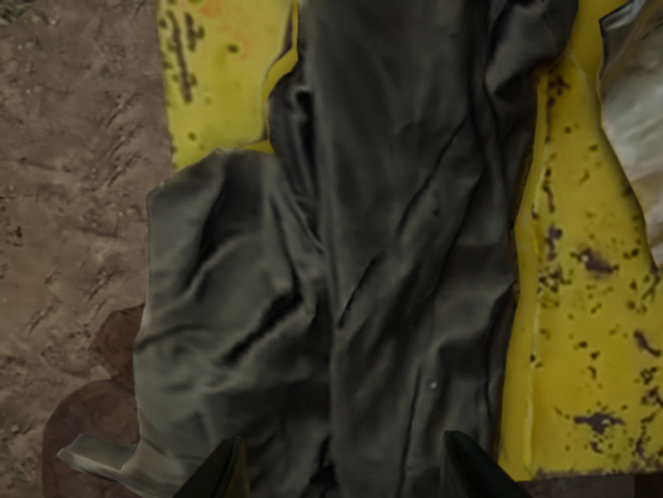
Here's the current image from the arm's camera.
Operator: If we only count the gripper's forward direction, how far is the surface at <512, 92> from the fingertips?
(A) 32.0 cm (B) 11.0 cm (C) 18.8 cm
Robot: C
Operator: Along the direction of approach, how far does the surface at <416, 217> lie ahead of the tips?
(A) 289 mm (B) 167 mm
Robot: B
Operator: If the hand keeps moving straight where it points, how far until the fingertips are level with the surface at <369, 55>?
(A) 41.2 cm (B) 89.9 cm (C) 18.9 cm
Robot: C
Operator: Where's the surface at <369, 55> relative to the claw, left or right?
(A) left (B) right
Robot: B
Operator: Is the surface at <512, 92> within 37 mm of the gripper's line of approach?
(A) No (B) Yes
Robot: A
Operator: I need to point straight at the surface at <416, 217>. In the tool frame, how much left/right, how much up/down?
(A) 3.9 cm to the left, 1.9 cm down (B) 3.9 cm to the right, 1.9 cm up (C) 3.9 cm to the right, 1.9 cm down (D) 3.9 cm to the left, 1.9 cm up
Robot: C
